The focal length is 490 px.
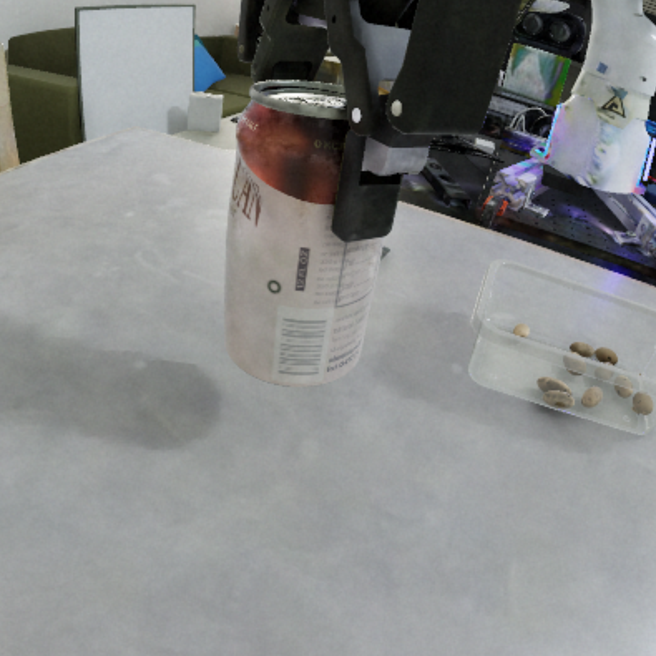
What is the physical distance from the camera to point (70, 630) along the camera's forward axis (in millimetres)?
156

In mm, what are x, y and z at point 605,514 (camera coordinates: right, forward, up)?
(150, 233, -109)

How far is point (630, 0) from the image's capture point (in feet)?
1.500

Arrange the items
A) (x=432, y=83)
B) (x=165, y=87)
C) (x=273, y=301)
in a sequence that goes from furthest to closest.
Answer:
(x=165, y=87), (x=273, y=301), (x=432, y=83)

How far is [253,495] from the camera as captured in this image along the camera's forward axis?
0.228 meters

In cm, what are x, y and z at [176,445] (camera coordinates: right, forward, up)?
(-7.7, 24.3, -6.2)

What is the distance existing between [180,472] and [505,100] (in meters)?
0.994

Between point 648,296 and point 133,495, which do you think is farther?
point 648,296

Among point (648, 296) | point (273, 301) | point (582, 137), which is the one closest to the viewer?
point (273, 301)

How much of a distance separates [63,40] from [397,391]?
5.745 ft

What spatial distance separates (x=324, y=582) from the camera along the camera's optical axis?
0.645 feet

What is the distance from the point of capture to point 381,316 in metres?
0.359

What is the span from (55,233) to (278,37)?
12.14 inches

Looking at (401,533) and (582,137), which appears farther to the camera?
(582,137)

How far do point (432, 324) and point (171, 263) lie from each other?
20.6 centimetres

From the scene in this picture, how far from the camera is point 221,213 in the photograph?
454 mm

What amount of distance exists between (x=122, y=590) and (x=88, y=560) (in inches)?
0.80

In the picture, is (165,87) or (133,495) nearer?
(133,495)

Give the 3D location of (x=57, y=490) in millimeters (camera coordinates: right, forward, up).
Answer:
(-129, 206, -82)

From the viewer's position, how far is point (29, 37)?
1.412 metres

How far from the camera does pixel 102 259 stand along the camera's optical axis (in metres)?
0.362

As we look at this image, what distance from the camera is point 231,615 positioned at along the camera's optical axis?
17.8 centimetres

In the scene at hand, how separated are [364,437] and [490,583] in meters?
0.104
